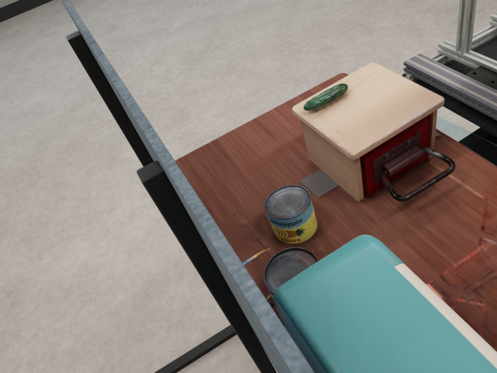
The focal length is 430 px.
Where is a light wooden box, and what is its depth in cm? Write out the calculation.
Location: (392, 103)
Edge pixels: (312, 161), (434, 92)
Size in the image = sqrt((434 - 312)^2 + (161 - 92)^2) = 140 px
True size: about 20.5 cm
Depth = focal length * true size / size in the image = 430 * 20.5 / 140 = 63.0 cm
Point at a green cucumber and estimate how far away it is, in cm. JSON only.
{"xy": [326, 97], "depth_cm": 61.6}
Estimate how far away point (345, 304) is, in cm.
35.7
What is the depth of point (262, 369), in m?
0.670
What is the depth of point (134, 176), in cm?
192.3
